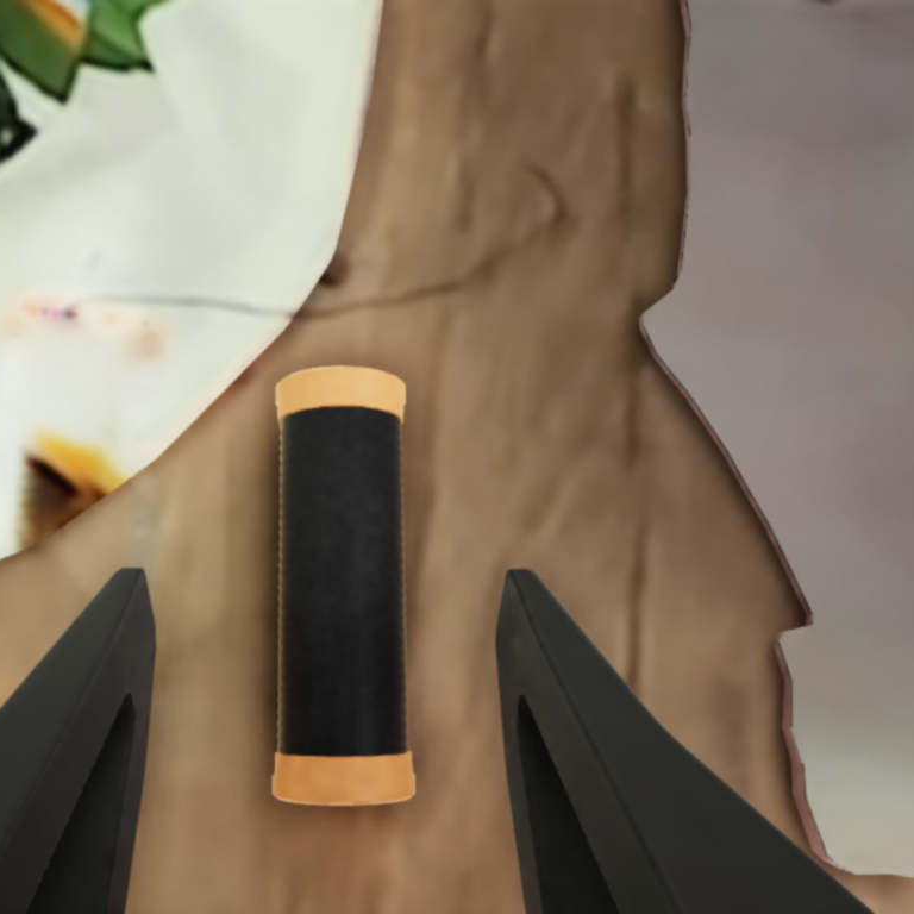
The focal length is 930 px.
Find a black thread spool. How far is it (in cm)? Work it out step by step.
Pixel: (340, 665)
Endpoints: (343, 366), (343, 805)
Size in the image = 805 - 366 = 439 px
Physical size ≈ 5.7 cm
Distance = focal length × physical size / size in the image = 930 × 5.7 / 439 = 12.1 cm
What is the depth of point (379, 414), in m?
0.129
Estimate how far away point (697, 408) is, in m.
0.144
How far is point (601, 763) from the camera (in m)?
0.079
